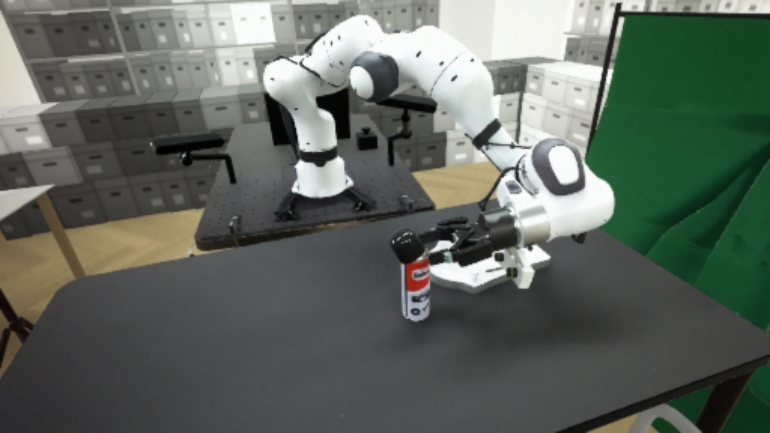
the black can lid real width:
5.2 centimeters.
